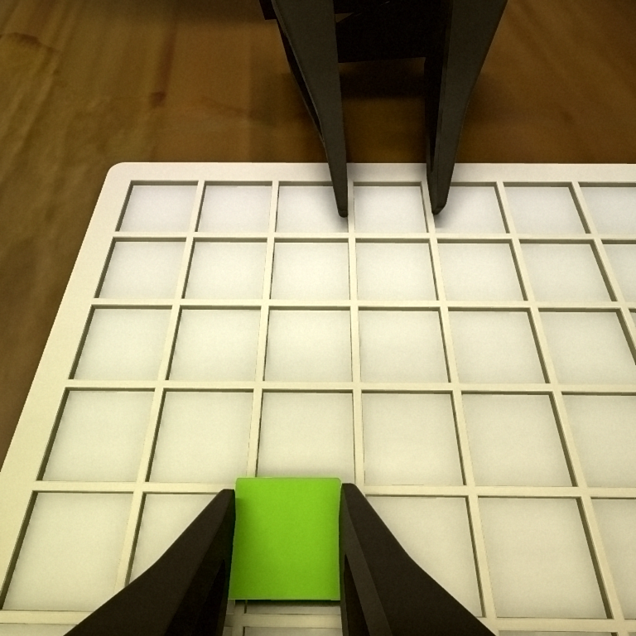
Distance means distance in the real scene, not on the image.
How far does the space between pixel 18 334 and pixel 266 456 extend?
0.095m

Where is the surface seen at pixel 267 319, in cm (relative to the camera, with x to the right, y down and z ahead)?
(-1.7, 0.0, 15.2)

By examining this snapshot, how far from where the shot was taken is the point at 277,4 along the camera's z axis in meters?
0.144

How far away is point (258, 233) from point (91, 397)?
0.258ft

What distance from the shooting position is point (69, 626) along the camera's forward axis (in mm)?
111

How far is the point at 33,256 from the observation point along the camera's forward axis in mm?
173

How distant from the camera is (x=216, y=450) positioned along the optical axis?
13.2 centimetres

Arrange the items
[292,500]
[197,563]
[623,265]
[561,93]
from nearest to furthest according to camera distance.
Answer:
[197,563] → [292,500] → [623,265] → [561,93]

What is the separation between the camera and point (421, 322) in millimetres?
154

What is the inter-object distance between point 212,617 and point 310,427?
5.6 centimetres

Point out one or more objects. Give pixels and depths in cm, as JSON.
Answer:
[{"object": "green square tile", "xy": [299, 557], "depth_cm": 10.6}]

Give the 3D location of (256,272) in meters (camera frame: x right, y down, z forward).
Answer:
(-0.022, -0.016, 0.165)

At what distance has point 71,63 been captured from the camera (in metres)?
0.239

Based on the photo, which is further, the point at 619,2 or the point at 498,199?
the point at 619,2

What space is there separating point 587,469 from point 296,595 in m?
0.086

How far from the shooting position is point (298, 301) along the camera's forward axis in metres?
0.155

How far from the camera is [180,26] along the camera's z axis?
0.257 meters

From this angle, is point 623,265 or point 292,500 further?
point 623,265
